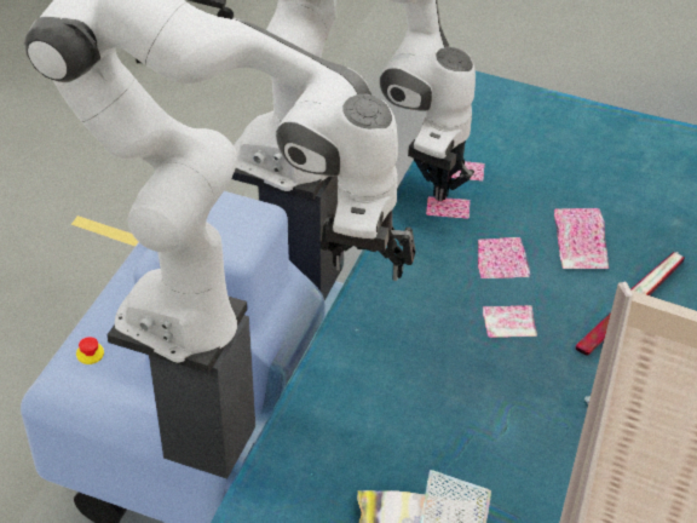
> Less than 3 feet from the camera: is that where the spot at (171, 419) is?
Nope
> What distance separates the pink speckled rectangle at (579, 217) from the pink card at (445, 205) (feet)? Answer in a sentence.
The estimated distance from the pink card at (445, 205) to the pink speckled rectangle at (579, 217) is 0.9 feet.
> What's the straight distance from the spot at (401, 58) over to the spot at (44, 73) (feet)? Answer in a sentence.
The real-world distance between the spot at (401, 58) and the spot at (44, 73) is approximately 2.5 feet.
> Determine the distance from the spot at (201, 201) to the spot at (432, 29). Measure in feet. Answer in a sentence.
As the crow flies, the spot at (201, 201) to the spot at (432, 29) is 2.1 feet.
